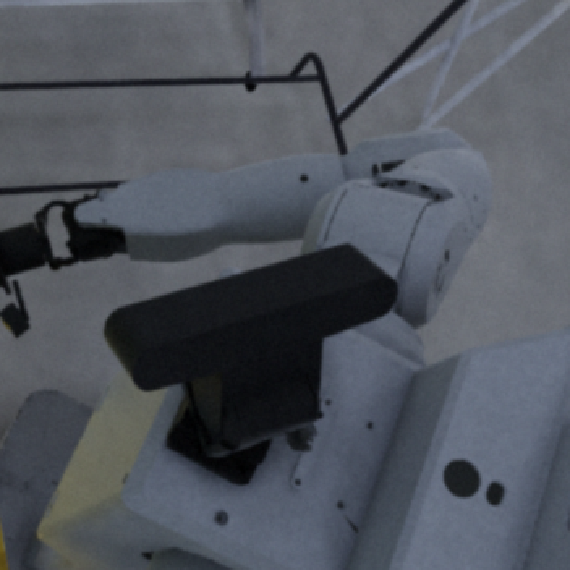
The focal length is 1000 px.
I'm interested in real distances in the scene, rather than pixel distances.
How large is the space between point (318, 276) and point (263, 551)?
7.34 inches

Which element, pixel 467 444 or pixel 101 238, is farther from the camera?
pixel 101 238

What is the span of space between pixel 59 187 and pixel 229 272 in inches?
56.60

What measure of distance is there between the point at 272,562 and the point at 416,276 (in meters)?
0.281

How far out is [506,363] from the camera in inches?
26.31

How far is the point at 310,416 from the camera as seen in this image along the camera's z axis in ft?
2.028

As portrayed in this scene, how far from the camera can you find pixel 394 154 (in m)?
1.238

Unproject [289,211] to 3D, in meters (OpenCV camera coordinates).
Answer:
(0.004, -0.089, 1.218)

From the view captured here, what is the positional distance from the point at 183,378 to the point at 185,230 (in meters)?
0.645

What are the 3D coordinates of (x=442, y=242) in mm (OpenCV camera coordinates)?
(128, -35, 841)

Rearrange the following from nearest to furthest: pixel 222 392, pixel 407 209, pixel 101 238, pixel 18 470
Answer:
pixel 222 392 → pixel 407 209 → pixel 101 238 → pixel 18 470

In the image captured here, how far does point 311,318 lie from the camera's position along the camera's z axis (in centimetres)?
59.3

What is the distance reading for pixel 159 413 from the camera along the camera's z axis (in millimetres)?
661

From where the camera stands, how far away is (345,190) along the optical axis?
86.8 centimetres

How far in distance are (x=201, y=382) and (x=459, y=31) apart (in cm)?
173.7

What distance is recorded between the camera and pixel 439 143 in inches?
48.82

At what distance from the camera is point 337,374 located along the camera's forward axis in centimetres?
70.7

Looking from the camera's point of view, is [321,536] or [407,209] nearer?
[321,536]

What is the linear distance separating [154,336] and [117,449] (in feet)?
0.752

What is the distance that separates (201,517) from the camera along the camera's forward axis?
0.642m

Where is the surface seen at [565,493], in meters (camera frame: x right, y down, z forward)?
(0.167, 0.125, 0.622)

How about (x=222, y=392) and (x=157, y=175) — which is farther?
(x=157, y=175)

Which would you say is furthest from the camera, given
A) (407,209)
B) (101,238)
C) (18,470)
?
(18,470)
